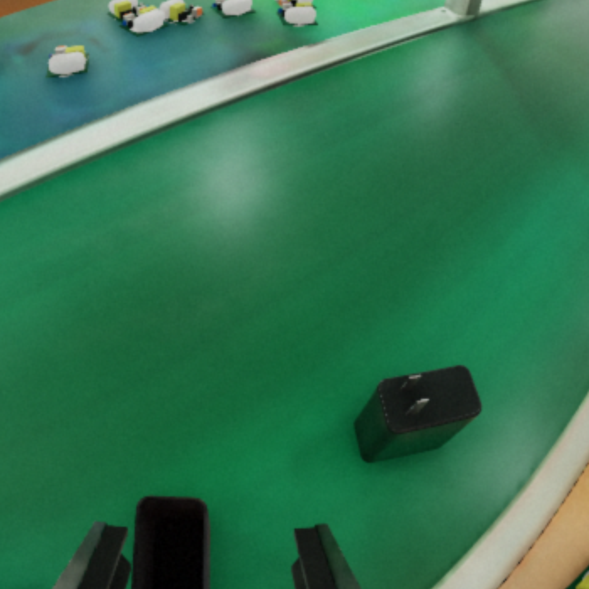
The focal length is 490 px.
(1) Which has the larger distance to the camera, the spot at pixel (399,448) or the spot at pixel (137,36)?
Solution: The spot at pixel (137,36).
(2) Which has the larger distance to the camera, the spot at pixel (583,438) or the black housing located at (169,561)?
Solution: The spot at pixel (583,438).
(3) What depth would a depth sensor at the camera report for the small black charger located at (418,423)?
Solution: 23.1 cm.
(4) please estimate depth for the spot at pixel (160,520)
Solution: 23.6 cm.
(5) The spot at pixel (500,524) is how far from the camera?
Solution: 24.5 cm.
